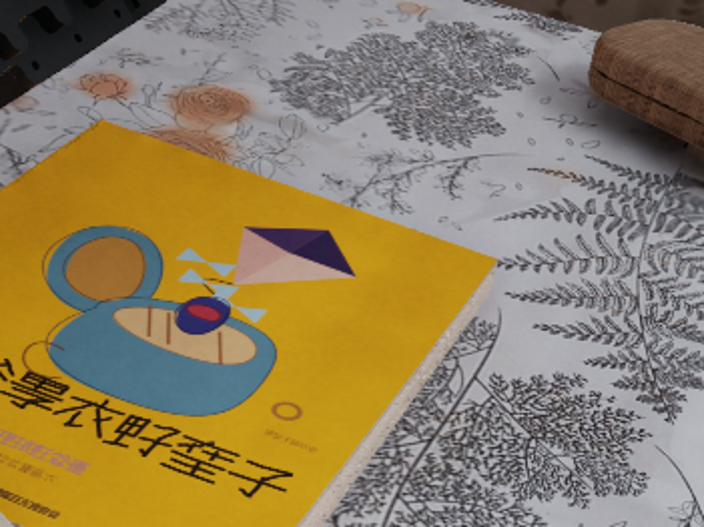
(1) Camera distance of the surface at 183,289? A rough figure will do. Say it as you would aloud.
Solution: forty-five centimetres
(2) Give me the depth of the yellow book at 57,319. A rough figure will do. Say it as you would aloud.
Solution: forty-three centimetres
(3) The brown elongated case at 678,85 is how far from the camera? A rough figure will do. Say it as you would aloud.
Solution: fifty-eight centimetres
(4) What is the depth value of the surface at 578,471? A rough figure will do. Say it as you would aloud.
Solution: forty-three centimetres
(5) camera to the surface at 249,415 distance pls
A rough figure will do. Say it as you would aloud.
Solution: forty-one centimetres
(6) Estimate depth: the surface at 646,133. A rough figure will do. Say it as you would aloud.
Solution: sixty-two centimetres
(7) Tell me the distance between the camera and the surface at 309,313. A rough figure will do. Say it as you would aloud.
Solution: forty-five centimetres
